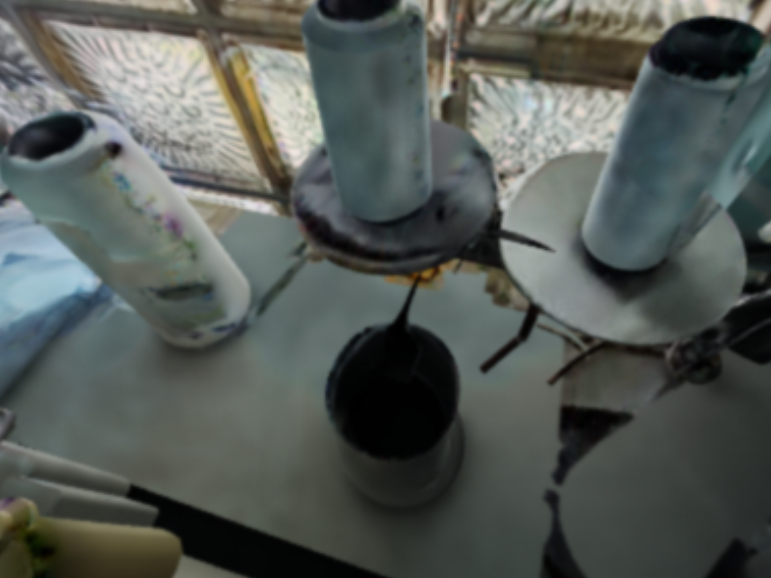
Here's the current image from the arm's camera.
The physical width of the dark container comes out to 3.0 inches.
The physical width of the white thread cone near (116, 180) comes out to 2.6 inches.
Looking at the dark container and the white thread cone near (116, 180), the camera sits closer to the white thread cone.
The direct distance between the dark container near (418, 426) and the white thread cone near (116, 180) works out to 9.0 inches.
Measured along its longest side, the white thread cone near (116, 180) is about 6.8 inches.
